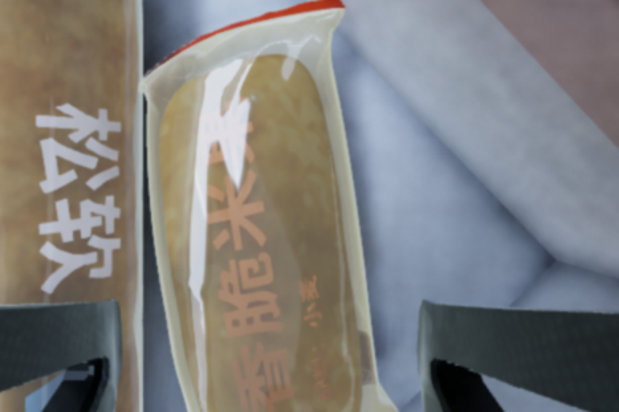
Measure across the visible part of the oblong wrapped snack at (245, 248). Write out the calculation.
Actual size ≈ 4.5 cm
Edges: (156, 261), (360, 233)
Size in the image = √((360 - 156)² + (261 - 233)²) = 206 px
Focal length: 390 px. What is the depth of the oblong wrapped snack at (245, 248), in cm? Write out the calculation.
Depth = focal length × actual size / size in the image = 390 × 4.5 / 206 = 8.5 cm
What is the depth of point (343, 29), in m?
0.101
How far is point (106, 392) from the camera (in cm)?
6.5
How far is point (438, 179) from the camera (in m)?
0.108
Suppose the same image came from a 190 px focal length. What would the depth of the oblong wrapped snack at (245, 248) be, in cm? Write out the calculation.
Depth = focal length × actual size / size in the image = 190 × 4.5 / 206 = 4.2 cm
